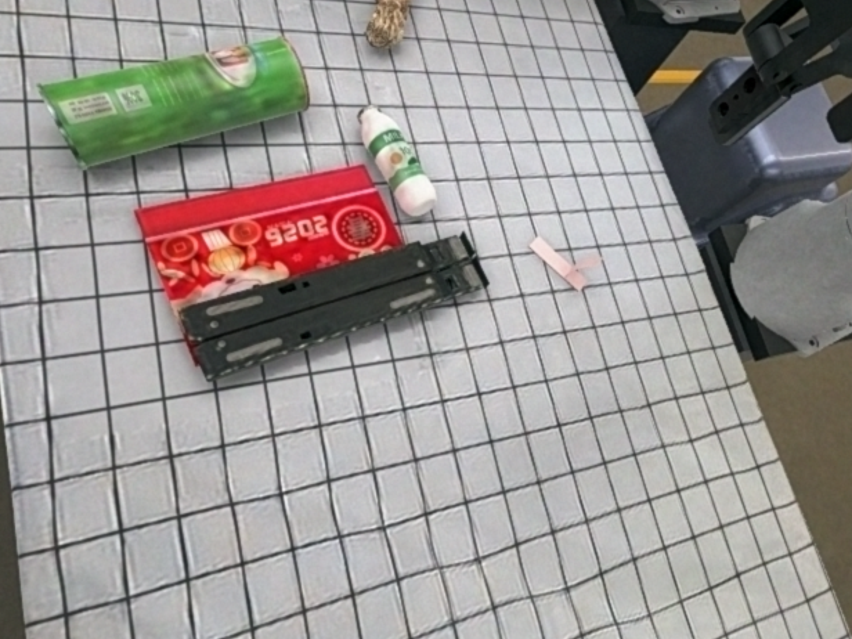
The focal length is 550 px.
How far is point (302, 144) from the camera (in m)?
0.544
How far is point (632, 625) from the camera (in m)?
0.506
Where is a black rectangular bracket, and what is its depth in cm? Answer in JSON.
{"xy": [375, 292], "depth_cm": 49.4}
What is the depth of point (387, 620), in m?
0.441
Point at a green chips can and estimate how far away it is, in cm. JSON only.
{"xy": [230, 85], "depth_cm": 47.3}
